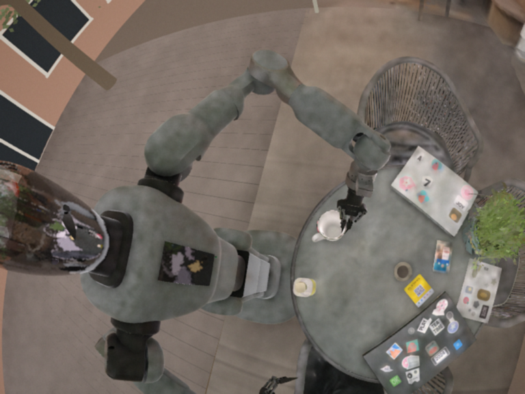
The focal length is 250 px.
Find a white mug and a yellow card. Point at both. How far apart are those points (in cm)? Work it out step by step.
White mug: pixel (331, 224), depth ~ 86.2 cm
Yellow card: pixel (422, 287), depth ~ 71.1 cm
Difference across the image ~ 37.9 cm
Depth difference = 86.2 - 71.1 = 15.1 cm
Straight-line distance = sqrt(difference across the image**2 + depth difference**2) = sqrt(37.9**2 + 15.1**2) = 40.8 cm
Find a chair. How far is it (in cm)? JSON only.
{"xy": [400, 152], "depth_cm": 120.6}
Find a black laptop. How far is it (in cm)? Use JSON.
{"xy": [431, 330], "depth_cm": 62.9}
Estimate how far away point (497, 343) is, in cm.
94.1
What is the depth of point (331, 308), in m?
0.792
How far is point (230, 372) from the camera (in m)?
1.470
